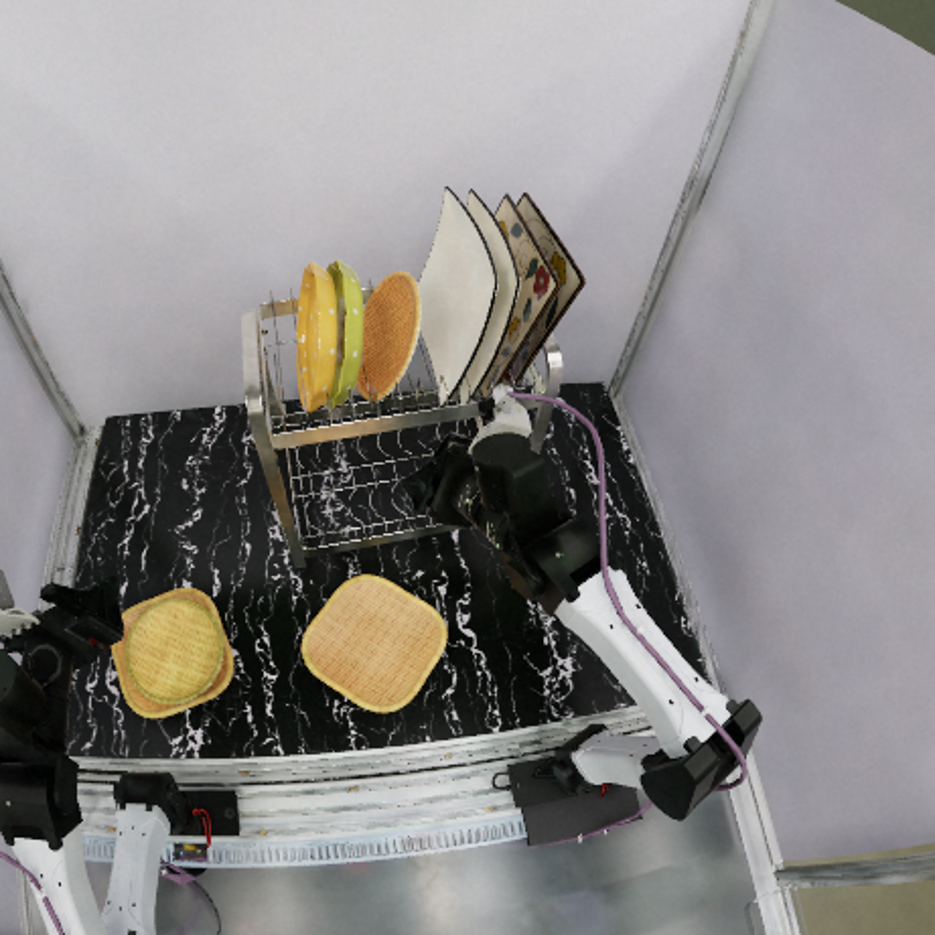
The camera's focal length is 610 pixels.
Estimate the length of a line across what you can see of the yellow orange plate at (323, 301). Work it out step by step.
Actual span ≈ 18.2 cm
Edges: (316, 263), (316, 409)
Span in pixels = 409 - 263 = 146 px
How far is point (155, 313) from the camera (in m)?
0.95
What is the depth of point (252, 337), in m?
0.72
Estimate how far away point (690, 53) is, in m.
0.74
